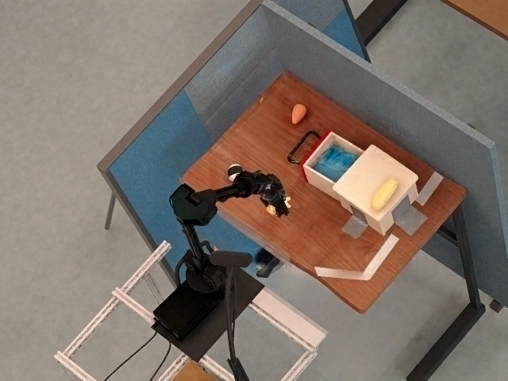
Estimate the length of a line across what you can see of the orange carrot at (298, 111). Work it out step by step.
Real size ≈ 5.0 cm
Edge pixels: (295, 123), (301, 104)
Apparent size = √((301 − 295)² + (123 − 104)²) = 20 px
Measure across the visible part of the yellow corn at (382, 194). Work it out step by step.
Real size ≈ 9.3 cm
Edge pixels: (372, 208), (396, 179)
Apparent size = √((396 − 372)² + (208 − 179)²) = 38 px
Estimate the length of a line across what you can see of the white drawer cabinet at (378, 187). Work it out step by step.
Real size ≈ 15.4 cm
Edge pixels: (358, 210), (400, 163)
Apparent size = √((400 − 358)² + (210 − 163)²) = 63 px
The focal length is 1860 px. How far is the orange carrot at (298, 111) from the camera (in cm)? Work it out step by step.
Depth = focal length × real size ÷ apparent size = 1860 × 5.0 ÷ 20 = 465.0 cm
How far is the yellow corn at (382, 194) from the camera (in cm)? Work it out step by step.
Depth = focal length × real size ÷ apparent size = 1860 × 9.3 ÷ 38 = 455.2 cm
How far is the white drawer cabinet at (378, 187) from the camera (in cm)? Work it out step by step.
Depth = focal length × real size ÷ apparent size = 1860 × 15.4 ÷ 63 = 454.7 cm
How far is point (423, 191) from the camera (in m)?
4.539
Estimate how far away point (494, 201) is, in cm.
445.7
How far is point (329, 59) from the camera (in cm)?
450.1
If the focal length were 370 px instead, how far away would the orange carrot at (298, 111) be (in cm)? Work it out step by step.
Depth = focal length × real size ÷ apparent size = 370 × 5.0 ÷ 20 = 92.5 cm
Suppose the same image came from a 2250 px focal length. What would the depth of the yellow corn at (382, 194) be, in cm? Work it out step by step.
Depth = focal length × real size ÷ apparent size = 2250 × 9.3 ÷ 38 = 550.7 cm
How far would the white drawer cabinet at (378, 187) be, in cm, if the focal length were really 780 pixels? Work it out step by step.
Depth = focal length × real size ÷ apparent size = 780 × 15.4 ÷ 63 = 190.7 cm
